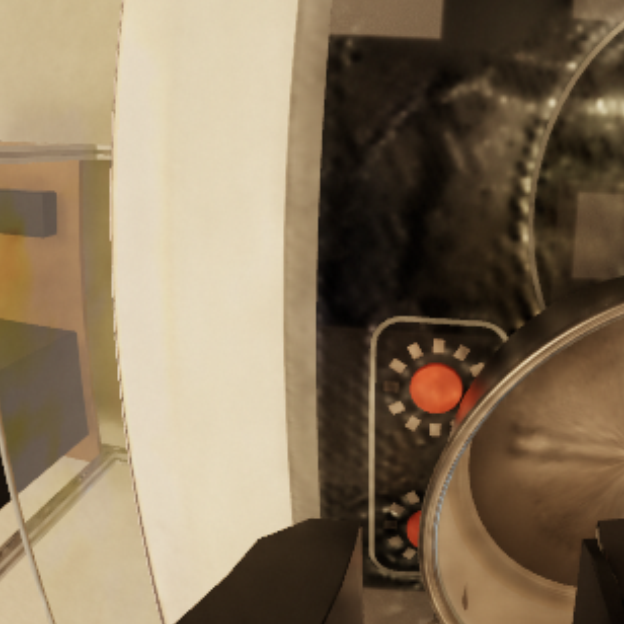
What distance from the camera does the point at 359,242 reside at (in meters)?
0.127

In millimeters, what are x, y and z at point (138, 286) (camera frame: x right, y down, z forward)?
(-41, -5, 146)

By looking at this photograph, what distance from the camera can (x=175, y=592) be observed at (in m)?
0.170

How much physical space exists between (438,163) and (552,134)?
2.4cm

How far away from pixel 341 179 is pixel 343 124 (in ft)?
0.037

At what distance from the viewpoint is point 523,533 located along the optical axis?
0.136 m

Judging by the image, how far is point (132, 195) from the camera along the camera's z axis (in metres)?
0.140

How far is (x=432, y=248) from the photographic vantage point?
0.125 metres

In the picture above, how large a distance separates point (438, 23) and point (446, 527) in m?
0.103

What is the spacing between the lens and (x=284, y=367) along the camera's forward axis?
0.140m

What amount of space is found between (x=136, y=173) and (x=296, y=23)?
0.050m

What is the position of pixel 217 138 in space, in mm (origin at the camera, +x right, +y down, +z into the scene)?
(-21, -37, 133)

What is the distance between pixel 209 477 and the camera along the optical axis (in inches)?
6.12

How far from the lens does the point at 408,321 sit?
130 millimetres

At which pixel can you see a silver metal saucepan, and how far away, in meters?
[622,365], 0.121 meters
